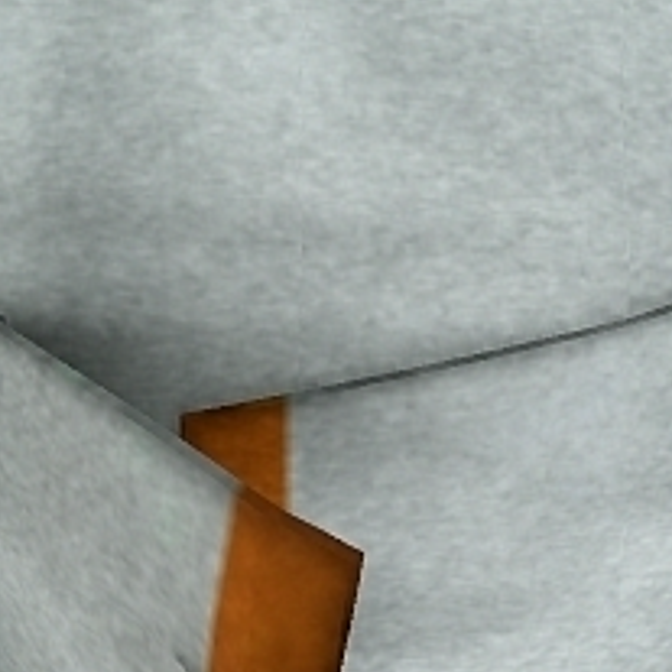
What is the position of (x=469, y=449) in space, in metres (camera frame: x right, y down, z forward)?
(0.029, 0.025, 0.183)

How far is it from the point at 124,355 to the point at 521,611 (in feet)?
0.353

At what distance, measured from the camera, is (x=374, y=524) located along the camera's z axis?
0.184m

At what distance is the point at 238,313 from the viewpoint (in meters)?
0.179

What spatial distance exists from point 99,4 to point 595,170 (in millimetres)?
114

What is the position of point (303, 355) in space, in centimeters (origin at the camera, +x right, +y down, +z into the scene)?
(-0.7, 0.4, 18.2)

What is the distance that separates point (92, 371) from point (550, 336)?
10.0cm

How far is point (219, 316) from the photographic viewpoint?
0.179 meters

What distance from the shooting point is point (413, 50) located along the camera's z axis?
0.571 feet

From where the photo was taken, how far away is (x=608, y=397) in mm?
185

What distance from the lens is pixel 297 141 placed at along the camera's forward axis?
17.5 centimetres

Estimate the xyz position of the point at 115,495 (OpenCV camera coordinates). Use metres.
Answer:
(-0.038, 0.028, 0.145)

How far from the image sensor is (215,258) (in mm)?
177

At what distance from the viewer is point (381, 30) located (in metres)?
0.173

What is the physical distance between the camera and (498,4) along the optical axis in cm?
17.4
